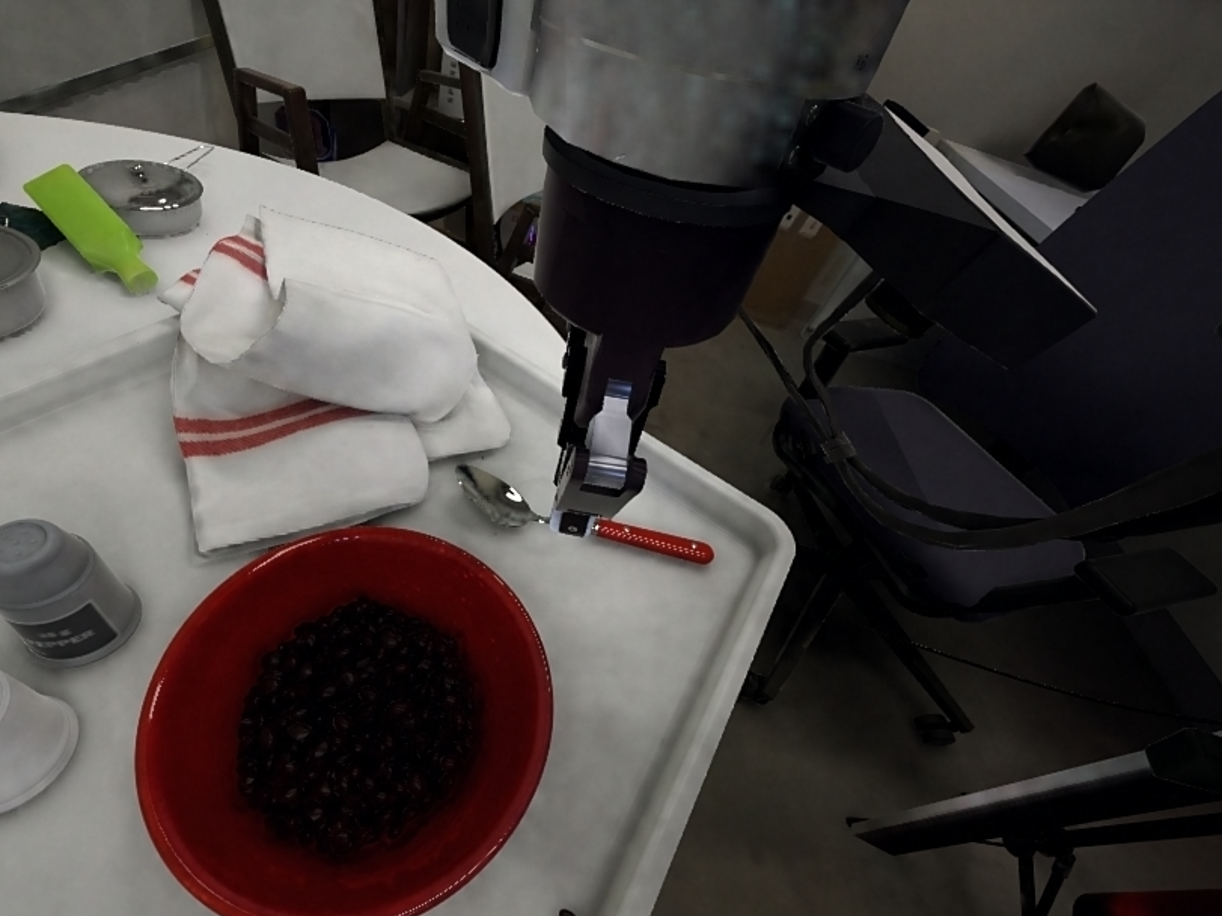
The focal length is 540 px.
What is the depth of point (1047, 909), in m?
0.84
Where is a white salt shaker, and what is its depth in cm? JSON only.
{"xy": [20, 741], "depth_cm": 20.2}
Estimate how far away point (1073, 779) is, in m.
0.17
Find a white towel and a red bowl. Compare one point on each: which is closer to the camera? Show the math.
White towel: pixel (354, 396), depth ≈ 34.5 cm
Red bowl: pixel (259, 601), depth ≈ 25.2 cm
Depths: 25.2 < 34.5
Answer: red bowl
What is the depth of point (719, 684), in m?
0.30
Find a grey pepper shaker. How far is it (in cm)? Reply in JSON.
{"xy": [54, 565], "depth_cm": 21.6}
